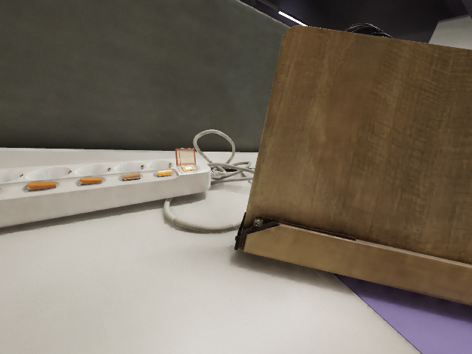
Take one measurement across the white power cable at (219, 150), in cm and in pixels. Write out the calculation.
Real size ≈ 11.1 cm
Edge pixels: (209, 130), (233, 175)
Apparent size = √((233 − 209)² + (175 − 130)²) = 51 px
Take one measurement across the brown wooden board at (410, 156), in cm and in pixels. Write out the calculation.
Real size ≈ 26.2 cm
Edge pixels: (381, 284), (437, 44)
Apparent size = √((437 − 381)² + (284 − 44)²) = 246 px
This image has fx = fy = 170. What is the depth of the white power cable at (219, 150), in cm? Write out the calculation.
Depth = focal length × real size / apparent size = 170 × 11.1 / 51 = 37.0 cm
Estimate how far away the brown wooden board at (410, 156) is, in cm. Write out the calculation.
Depth = focal length × real size / apparent size = 170 × 26.2 / 246 = 18.1 cm
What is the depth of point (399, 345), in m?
0.142
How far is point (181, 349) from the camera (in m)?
0.118
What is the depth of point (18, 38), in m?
0.309
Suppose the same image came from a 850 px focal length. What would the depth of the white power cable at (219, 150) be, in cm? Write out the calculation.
Depth = focal length × real size / apparent size = 850 × 11.1 / 51 = 185.0 cm
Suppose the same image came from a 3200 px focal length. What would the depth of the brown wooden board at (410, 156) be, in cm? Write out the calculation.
Depth = focal length × real size / apparent size = 3200 × 26.2 / 246 = 340.8 cm
